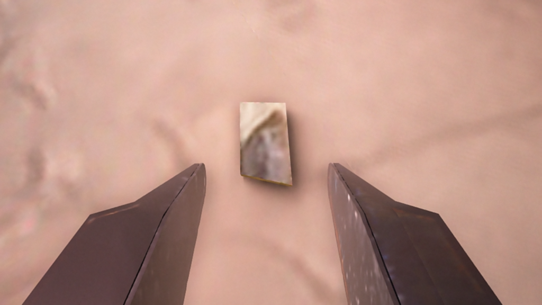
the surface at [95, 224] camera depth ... 0.060 meters
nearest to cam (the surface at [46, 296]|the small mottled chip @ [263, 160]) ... the surface at [46, 296]
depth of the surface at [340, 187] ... 0.079 meters
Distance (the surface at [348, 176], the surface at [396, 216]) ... 0.022 meters
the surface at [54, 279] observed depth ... 0.049 meters
